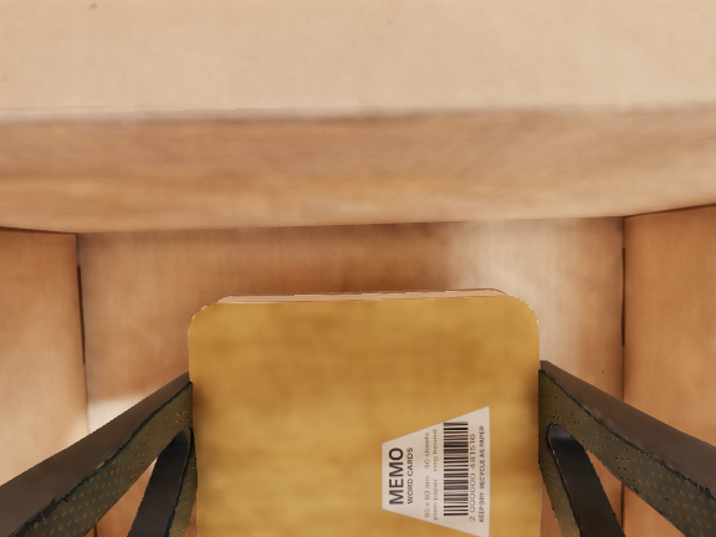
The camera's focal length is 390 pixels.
<question>Compared with the surface at (x=174, y=327), is the surface at (x=402, y=170) farther from the camera? (yes/no)</question>
<answer>no</answer>
<question>quick q: the surface at (x=390, y=300) farther from cam than the surface at (x=131, y=98)? (yes/no)</question>
<answer>yes</answer>
<question>between the surface at (x=128, y=8) and the surface at (x=159, y=441) which is further from camera</question>
<answer>the surface at (x=159, y=441)</answer>
<question>Along the viewing direction, how far away is the surface at (x=639, y=526)?</question>
<answer>approximately 128 mm</answer>
<question>How far does the surface at (x=159, y=441) sit from the surface at (x=639, y=526)?</question>
<answer>approximately 150 mm</answer>
<question>What's the 3D distance the surface at (x=131, y=98) to the surface at (x=128, y=8)?</question>
<answer>approximately 9 mm</answer>
